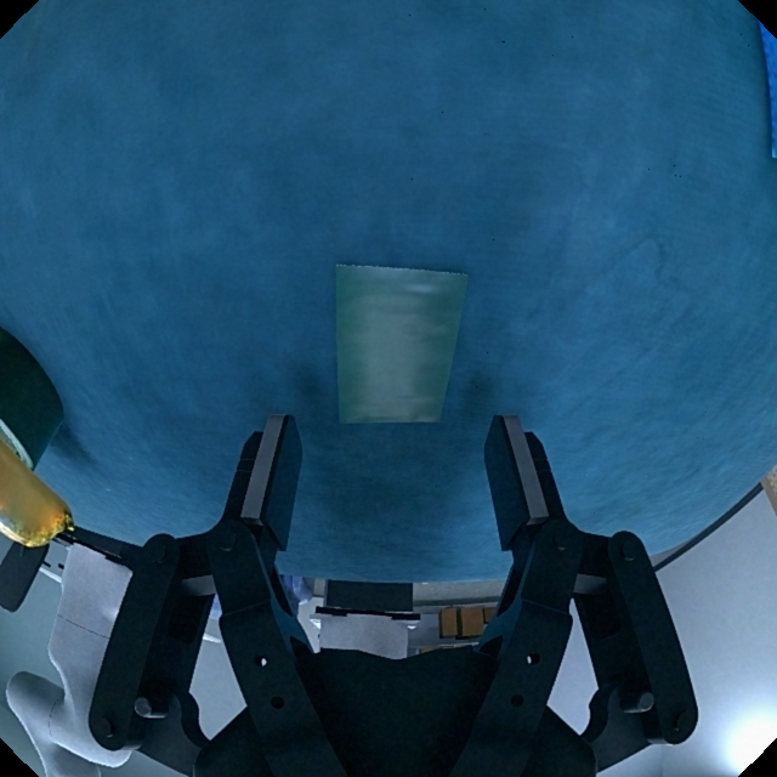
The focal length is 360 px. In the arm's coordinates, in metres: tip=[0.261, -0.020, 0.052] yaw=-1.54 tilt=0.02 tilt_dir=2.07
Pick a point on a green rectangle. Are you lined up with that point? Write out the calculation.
Green rectangle: at (404, 384)
Going straight down, the gripper lands at: (394, 357)
Offset right in the image ≈ 0.005 m
Offset up in the image ≈ -0.014 m
Image right, in the arm's axes = (cos(yaw), sin(yaw)) = (cos(-1.54), sin(-1.54)) = (0.031, -1.000)
Image up, in the arm's axes = (-sin(yaw), cos(yaw)) = (1.000, 0.031)
Move = offset right × image right + offset up × image up = 0.005 × (0.031, -1.000) + (-0.014) × (1.000, 0.031) = (-0.014, -0.005) m
New position = tip + move = (0.261, -0.020) + (-0.014, -0.005) = (0.247, -0.025) m
Distance to move = √((-0.014)² + (-0.005)²) = 0.015 m
Lined up (within 0.02 m)? 0.015 < 0.02, so yes
